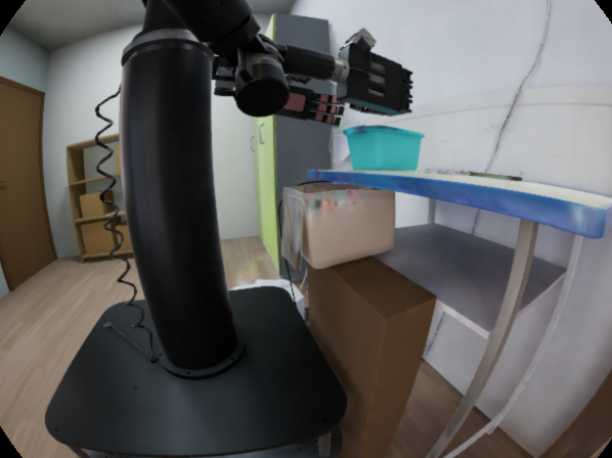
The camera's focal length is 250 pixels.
Q: Which is farther out, the wardrobe at pixel 271,125 or the open rectangular box at pixel 315,212?
A: The wardrobe is further.
Q: Depth of the teal plastic bin at pixel 390,144 from the viewer?
A: Around 22.2 inches.
Q: Given 24 inches, is the spot at 127,128 nearer the camera than that? Write 1 for yes and 0 for no.
A: 1
Q: Measure the spot at 208,1 to the teal plastic bin at pixel 390,144, straight line.
A: Roughly 19.6 inches.
Q: What's the depth of the spot at 82,350 in this frame?
A: Around 15.5 inches.
Q: Guess how far the spot at 271,118 is from the lens.
A: Maybe 57.3 inches.
